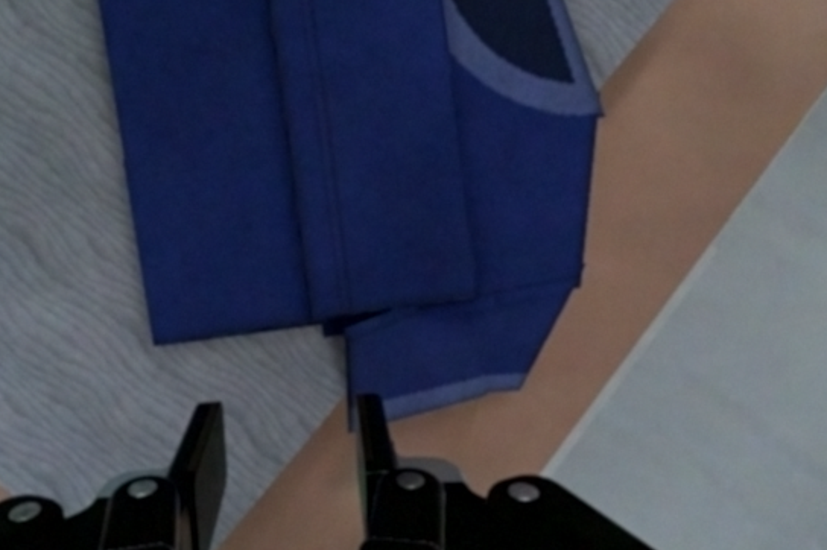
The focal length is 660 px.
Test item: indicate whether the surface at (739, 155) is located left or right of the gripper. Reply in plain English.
With respect to the fingers, the surface at (739, 155) is located on the right.
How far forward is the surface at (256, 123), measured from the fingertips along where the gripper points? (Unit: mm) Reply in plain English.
Moving straight along its axis, the tool tip reaches the level of the surface at (256, 123) after 151 mm.
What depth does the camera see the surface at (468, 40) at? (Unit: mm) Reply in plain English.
The camera depth at the surface at (468, 40) is 303 mm.
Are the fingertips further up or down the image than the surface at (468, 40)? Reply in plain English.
The fingertips are further down in the image.
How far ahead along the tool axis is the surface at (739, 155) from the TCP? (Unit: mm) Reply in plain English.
The forward offset of the surface at (739, 155) from the gripper's fingertips along the approach axis is 253 mm.
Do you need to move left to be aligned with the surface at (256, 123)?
Yes.
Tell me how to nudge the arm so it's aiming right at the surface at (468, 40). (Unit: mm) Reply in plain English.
Lining up the fingers on the surface at (468, 40) means moving them 76 mm to the right and 111 mm up.
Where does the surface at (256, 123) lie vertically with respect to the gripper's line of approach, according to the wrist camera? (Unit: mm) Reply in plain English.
On the wrist cam picture, the surface at (256, 123) is away from where the fingers aim, vertically, by 74 mm up.
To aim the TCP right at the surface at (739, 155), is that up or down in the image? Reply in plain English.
In image space, the end effector points at the surface at (739, 155) after moving up.
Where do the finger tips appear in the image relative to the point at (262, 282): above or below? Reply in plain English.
The finger tips appear below the point at (262, 282) in the image.
